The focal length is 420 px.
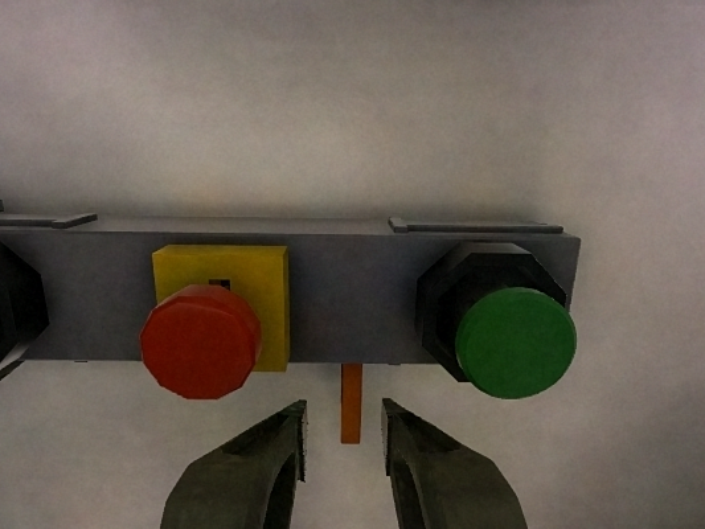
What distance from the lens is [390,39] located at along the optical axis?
158 mm

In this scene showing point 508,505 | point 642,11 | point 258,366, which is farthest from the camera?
point 642,11

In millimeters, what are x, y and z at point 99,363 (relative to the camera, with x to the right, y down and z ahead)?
(-116, 45, 189)

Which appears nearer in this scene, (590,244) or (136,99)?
(136,99)

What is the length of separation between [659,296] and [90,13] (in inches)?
10.17

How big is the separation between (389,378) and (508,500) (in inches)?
3.93

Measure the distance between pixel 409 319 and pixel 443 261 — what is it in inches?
0.98

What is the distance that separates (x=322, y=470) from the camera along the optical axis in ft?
0.680

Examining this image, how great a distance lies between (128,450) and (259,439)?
11.0cm

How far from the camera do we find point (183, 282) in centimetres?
12.9

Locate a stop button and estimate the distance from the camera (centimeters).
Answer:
[224,331], 10.6 centimeters

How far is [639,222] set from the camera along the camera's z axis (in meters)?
0.179

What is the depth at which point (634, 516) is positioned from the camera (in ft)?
0.720

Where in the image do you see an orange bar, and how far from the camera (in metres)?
(347,369), 0.158 metres

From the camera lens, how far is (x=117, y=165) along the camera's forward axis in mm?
167

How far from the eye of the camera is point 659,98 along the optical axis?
0.167 metres

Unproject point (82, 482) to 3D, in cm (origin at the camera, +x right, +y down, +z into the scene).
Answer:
(-13.5, 10.9, 20.6)

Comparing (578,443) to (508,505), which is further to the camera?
(578,443)

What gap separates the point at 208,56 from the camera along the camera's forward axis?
6.21 inches
